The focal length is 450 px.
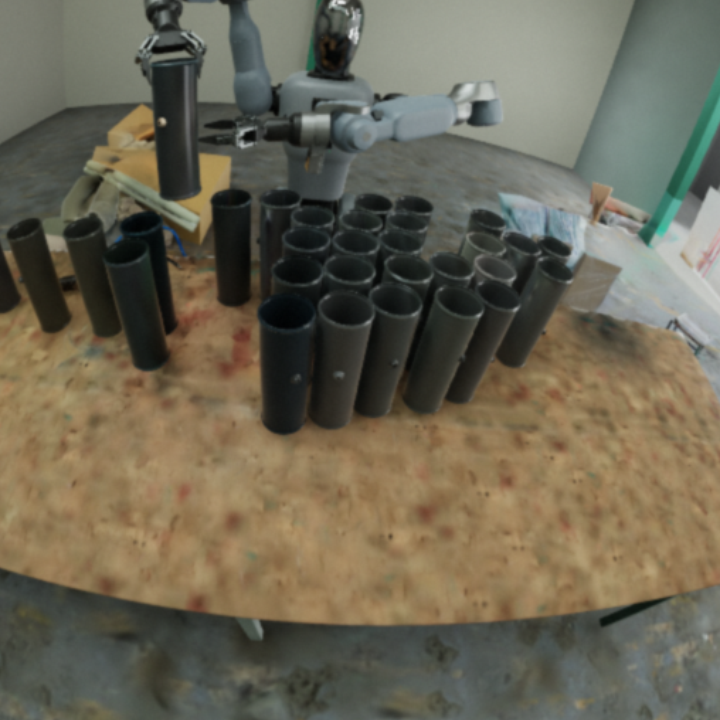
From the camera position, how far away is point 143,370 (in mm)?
884

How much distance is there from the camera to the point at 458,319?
2.389 feet

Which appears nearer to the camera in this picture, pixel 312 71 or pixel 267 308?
pixel 267 308

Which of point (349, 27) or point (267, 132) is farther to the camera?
point (349, 27)

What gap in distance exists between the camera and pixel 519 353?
3.339ft

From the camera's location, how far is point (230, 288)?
1015 mm

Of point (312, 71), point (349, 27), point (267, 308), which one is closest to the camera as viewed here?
point (267, 308)

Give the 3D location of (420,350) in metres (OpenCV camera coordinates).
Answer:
(0.111, -0.017, 0.829)

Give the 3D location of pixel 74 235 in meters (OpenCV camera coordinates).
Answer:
(-0.597, -0.268, 0.797)

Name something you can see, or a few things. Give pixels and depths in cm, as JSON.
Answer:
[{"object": "dark grey cylinder", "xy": [461, 319], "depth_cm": 72.6}, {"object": "tall grey metal cylinder", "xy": [172, 156], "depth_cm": 73.6}]

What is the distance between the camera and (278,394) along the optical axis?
74.8 cm

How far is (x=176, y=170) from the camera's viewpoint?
2.484 feet

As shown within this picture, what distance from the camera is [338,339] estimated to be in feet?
2.249

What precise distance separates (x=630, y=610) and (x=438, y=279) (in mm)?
1367

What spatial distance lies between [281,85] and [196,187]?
557mm

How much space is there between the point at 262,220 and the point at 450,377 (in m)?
0.505

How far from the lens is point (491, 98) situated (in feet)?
2.916

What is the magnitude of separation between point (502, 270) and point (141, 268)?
696mm
